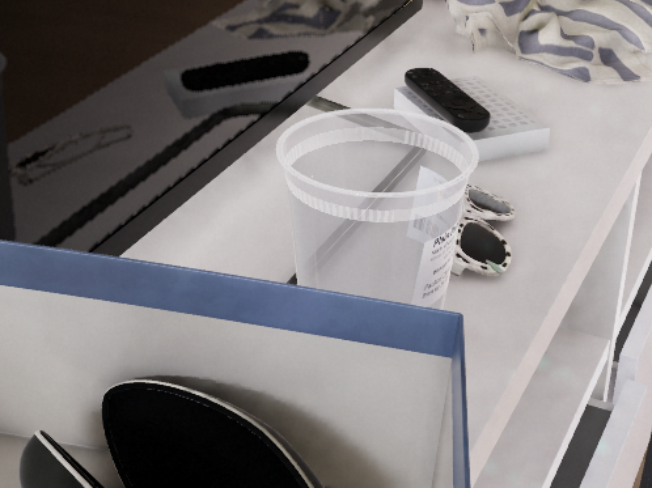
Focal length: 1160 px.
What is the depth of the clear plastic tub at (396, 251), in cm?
65.2
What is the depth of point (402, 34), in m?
1.238
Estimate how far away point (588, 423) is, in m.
1.104
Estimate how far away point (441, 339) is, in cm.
50.4
